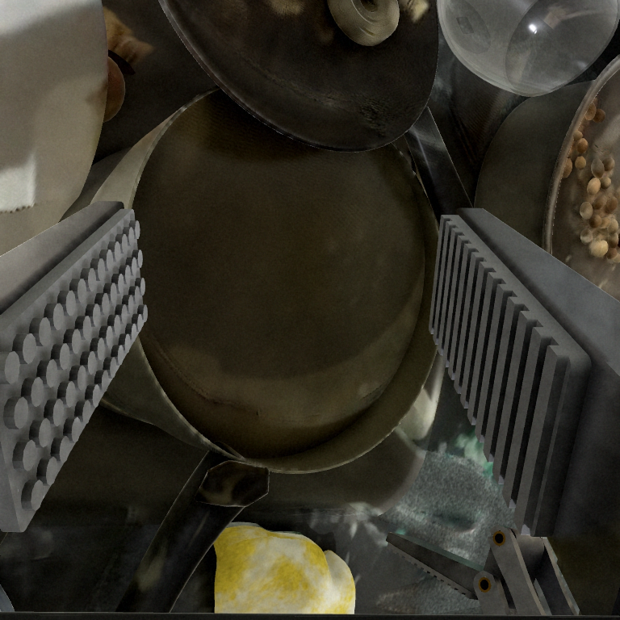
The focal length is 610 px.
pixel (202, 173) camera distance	27.9 cm
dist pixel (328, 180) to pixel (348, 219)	2.5 cm
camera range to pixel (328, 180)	32.4 cm
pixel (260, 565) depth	32.2 cm
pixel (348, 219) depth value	33.5 cm
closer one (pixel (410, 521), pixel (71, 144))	Pixel (71, 144)
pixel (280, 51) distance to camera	29.2 cm
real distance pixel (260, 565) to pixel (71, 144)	26.1 cm
